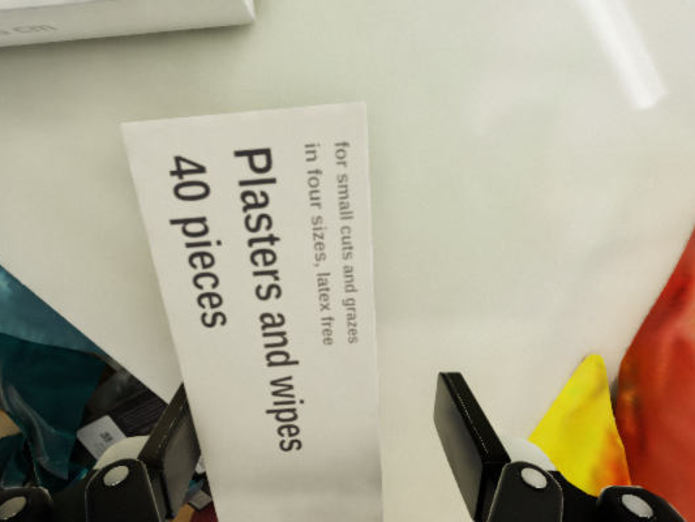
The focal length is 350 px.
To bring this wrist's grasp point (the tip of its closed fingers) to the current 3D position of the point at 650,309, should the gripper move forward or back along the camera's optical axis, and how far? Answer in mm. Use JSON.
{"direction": "forward", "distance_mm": 30}

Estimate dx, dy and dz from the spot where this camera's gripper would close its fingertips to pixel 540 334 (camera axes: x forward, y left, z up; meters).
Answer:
(0.031, -0.095, 0.011)

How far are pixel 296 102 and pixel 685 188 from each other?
0.154 meters

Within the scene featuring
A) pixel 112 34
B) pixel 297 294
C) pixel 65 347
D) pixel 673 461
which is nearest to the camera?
pixel 297 294

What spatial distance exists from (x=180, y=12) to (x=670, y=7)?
160 mm

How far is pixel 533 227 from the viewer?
14.9 centimetres

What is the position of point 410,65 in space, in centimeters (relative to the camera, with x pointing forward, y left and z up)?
(12.6, -2.2, 6.8)

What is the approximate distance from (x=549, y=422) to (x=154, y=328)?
0.631ft

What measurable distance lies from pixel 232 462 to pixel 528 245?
136 mm

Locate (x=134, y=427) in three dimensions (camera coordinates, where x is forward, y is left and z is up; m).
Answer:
(0.342, 0.214, -0.167)

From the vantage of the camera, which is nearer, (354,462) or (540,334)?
(354,462)

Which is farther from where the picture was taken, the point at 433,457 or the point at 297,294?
the point at 433,457

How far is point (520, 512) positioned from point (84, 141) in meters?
0.171

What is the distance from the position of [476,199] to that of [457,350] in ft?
0.225

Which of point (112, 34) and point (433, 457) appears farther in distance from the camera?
point (433, 457)

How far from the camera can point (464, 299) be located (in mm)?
157

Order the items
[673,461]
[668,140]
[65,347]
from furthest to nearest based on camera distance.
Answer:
[65,347] → [673,461] → [668,140]

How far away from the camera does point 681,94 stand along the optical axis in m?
0.136

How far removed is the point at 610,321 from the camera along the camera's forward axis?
165 mm

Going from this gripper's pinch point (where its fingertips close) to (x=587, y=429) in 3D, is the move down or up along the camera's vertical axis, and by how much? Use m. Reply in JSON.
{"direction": "down", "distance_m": 0.036}

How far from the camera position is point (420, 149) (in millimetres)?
135

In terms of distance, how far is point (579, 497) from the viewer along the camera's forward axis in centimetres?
8.4

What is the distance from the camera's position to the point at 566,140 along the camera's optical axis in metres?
0.138

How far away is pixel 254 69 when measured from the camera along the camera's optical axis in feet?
0.402

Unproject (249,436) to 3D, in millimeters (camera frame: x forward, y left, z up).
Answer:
(104, 29, -52)

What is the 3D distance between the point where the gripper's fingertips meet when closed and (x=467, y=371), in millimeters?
73

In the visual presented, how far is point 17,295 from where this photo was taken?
0.282 metres
